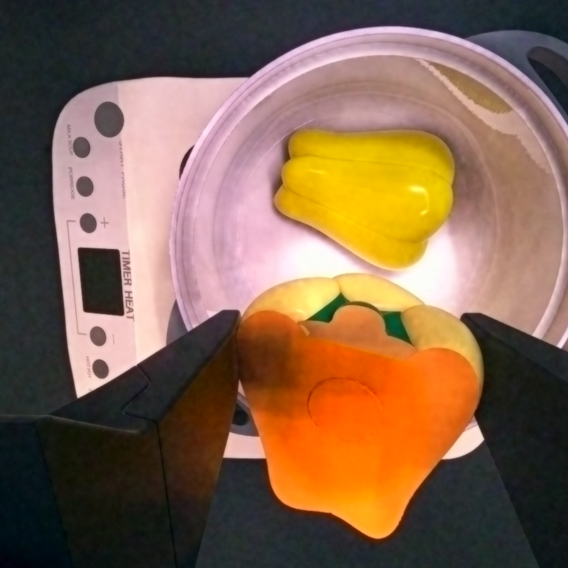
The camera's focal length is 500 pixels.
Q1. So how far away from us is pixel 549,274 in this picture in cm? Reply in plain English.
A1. Pixel 549,274 appears at a camera distance of 14.7 cm.

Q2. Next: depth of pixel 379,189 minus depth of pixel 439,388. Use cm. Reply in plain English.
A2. From the camera, pixel 379,189 is more distant than pixel 439,388 by 6.7 cm.

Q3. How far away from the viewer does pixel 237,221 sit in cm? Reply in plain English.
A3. Along the camera's viewing axis, pixel 237,221 is 18.9 cm out.

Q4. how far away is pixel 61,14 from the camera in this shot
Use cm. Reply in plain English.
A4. Pixel 61,14 appears at a camera distance of 21.2 cm.

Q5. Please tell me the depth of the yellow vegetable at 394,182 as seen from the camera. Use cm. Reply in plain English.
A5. In camera coordinates, the yellow vegetable at 394,182 has a depth of 16.0 cm.

